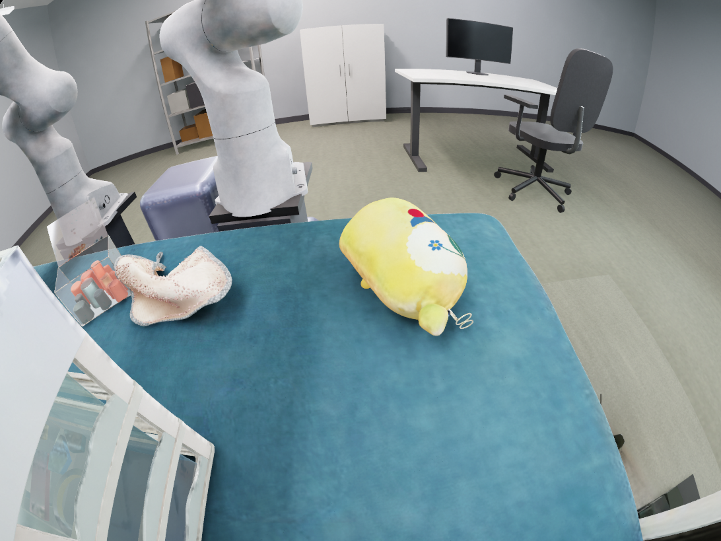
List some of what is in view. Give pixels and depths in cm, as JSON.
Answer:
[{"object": "clear box", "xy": [97, 292], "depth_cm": 36.3}, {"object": "speckled cream towel", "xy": [191, 292], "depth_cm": 32.8}]

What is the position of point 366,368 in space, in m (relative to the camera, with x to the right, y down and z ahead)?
(0.006, 0.097, 0.307)

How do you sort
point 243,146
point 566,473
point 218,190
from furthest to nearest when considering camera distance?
1. point 218,190
2. point 243,146
3. point 566,473

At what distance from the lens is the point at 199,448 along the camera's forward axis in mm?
218

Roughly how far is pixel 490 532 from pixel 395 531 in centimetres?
7.7

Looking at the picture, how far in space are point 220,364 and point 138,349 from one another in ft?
0.434

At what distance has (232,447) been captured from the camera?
245mm

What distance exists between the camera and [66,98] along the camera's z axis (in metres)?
0.372

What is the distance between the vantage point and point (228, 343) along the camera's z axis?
33.7cm

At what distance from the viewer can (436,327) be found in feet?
0.967

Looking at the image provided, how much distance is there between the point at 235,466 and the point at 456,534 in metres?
0.196

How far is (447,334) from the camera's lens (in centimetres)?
33.1

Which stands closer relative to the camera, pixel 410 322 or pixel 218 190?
pixel 410 322

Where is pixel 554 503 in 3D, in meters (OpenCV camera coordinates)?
(0.164, 0.196, 0.181)

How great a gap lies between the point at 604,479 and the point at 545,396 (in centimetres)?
10.9

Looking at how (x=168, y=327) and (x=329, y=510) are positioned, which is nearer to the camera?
(x=329, y=510)

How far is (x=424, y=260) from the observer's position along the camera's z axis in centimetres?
30.9

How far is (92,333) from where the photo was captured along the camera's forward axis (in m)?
0.352
